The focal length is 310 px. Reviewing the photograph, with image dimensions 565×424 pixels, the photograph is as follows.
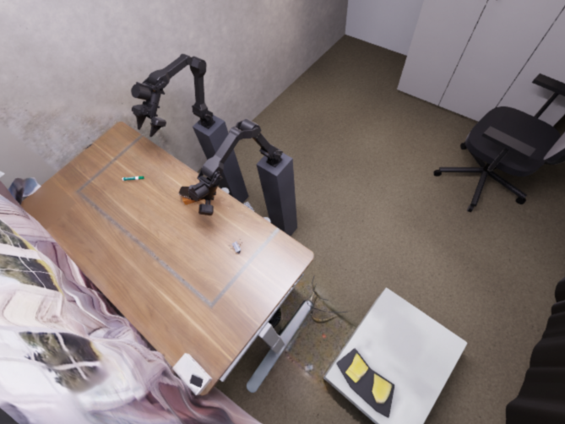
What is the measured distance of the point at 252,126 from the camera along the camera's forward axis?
130.6 centimetres

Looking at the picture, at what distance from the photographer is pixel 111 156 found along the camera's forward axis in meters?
1.792

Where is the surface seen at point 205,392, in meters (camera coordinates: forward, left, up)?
(1.186, 0.297, -0.692)

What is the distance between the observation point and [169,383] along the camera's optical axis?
39.90 inches

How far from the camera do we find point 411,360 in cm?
170.4

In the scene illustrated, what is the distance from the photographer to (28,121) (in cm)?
153.5

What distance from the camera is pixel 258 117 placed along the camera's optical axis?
3.037 meters

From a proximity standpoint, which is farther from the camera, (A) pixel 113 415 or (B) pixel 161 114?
(B) pixel 161 114

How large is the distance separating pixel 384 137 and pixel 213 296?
213.9 centimetres

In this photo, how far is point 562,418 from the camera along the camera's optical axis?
55.17 inches

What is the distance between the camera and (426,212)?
243.9cm

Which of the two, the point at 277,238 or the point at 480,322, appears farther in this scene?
the point at 480,322

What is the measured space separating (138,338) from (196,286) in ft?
1.036

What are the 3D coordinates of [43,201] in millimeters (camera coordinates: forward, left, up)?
(1674, 1322, 59)

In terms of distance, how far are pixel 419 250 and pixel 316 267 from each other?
745 millimetres

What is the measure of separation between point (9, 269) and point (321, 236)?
1.888m

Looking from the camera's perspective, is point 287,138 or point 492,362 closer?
point 492,362
